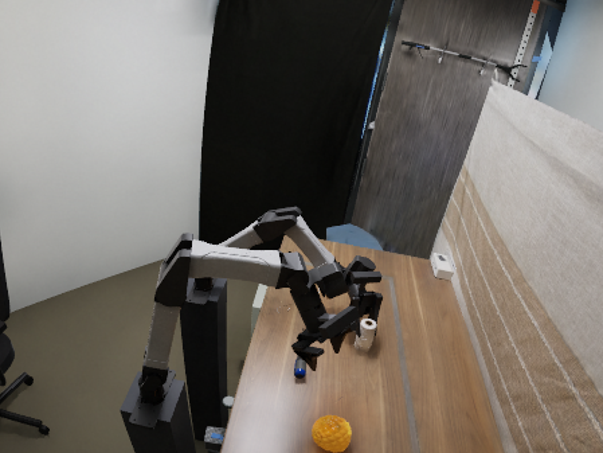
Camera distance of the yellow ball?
around 903 millimetres
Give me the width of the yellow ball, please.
around 92 millimetres
